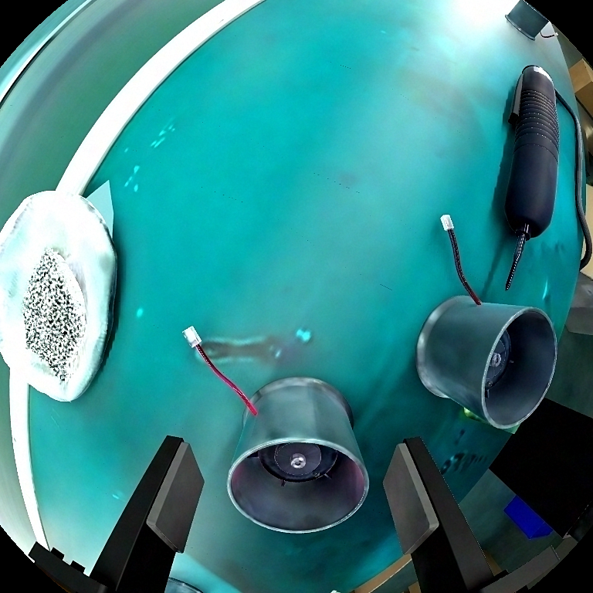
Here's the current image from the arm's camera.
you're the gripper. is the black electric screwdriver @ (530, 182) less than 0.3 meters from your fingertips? yes
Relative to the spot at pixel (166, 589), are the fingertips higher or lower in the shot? higher
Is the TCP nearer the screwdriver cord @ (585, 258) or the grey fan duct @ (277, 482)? grey fan duct
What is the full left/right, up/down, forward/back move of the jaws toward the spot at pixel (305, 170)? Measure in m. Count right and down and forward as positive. (0.006, -0.115, 0.078)
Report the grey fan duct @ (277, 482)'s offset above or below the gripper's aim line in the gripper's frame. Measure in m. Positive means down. 0.032
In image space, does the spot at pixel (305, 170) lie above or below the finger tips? above
